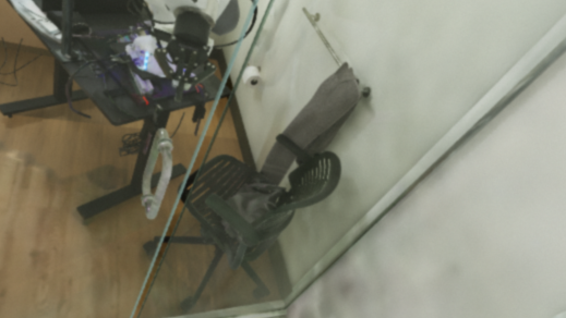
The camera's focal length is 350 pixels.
Prompt: does the spot at pixel x=525, y=191 sit closer to the lens than the spot at pixel x=378, y=292 does
Return JSON.
Response: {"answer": true}

Prompt: From the camera's viewpoint, is the spot at pixel x=561, y=295 closer in than the spot at pixel x=442, y=302? Return JSON.
Response: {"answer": true}

Prompt: What's the camera depth reading for the spot at pixel x=550, y=171? Measure in mm. Return JSON.
Response: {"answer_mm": 844}

Prompt: How far is the spot at pixel x=550, y=171 to the spot at pixel x=373, y=313? Measure in mm. Return JSON.
Response: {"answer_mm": 793}

Prompt: Does the spot at pixel x=373, y=313 lie beyond 600 millimetres of the camera? Return JSON.
Response: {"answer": true}

Prompt: Estimate depth: the spot at pixel x=453, y=296. Measure in mm. Return JSON.
Response: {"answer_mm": 1048}

Prompt: Next, the distance between the spot at pixel x=453, y=296 and the spot at pixel x=442, y=302. Measure in mm. Return JSON.
Response: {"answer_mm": 46}

Prompt: Please compute the straight-line distance between the spot at pixel x=525, y=191 and the spot at pixel x=561, y=295. Measure in mm. Return JSON.
Response: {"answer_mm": 250}

